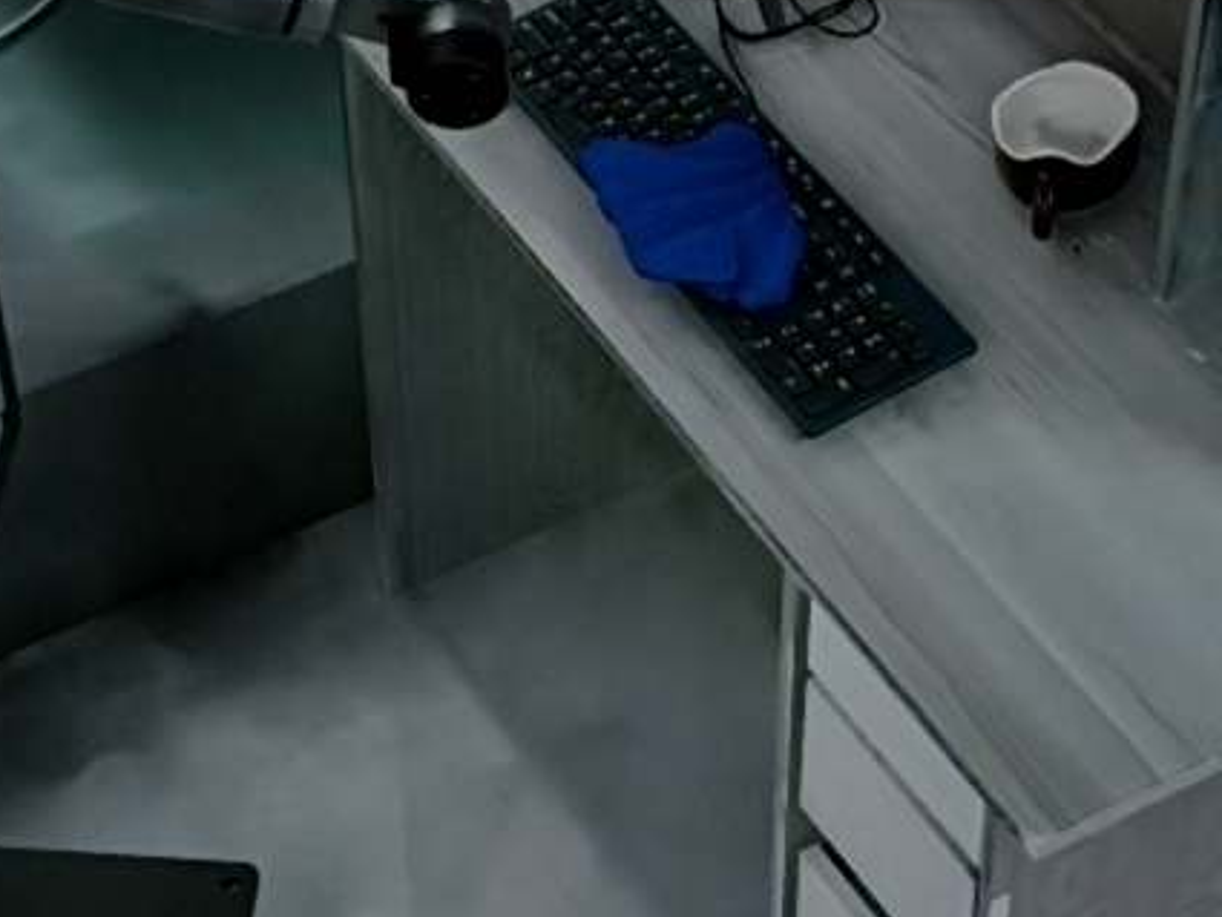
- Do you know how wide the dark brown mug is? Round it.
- roughly 0.1 meters
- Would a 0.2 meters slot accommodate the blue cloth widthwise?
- yes
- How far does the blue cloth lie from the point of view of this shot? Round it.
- That's 2.3 meters.
